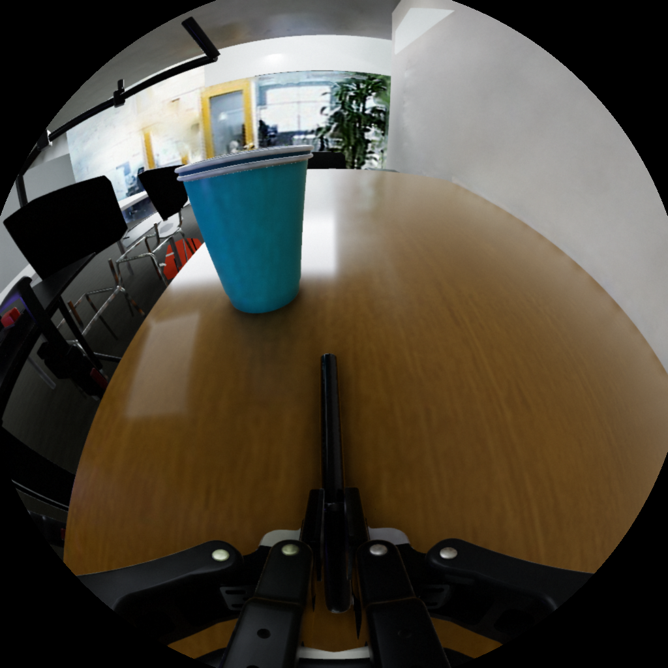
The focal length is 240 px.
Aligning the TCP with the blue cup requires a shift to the left.
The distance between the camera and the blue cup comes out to 129 millimeters.
